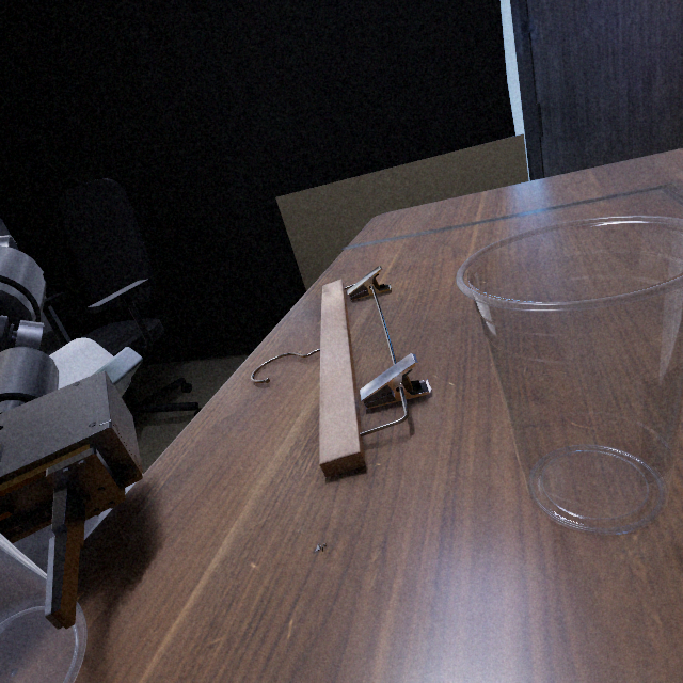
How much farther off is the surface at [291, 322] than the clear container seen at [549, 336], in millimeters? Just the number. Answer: 397
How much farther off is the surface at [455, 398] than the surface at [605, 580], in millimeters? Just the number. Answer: 143
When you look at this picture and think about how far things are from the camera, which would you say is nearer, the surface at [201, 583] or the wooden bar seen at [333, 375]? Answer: surface at [201, 583]
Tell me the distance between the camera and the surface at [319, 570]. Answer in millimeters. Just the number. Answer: 243
